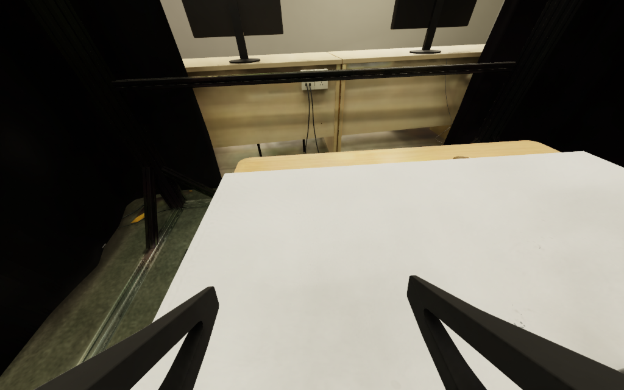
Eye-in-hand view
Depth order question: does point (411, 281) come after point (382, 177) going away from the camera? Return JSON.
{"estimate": false}
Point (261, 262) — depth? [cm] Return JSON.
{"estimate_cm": 25.1}
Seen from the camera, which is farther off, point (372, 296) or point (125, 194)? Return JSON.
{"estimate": "point (125, 194)"}
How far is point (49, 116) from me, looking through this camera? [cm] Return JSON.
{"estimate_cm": 87.0}
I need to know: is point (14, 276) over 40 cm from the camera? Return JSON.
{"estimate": true}
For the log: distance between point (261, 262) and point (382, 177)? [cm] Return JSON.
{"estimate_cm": 27.3}
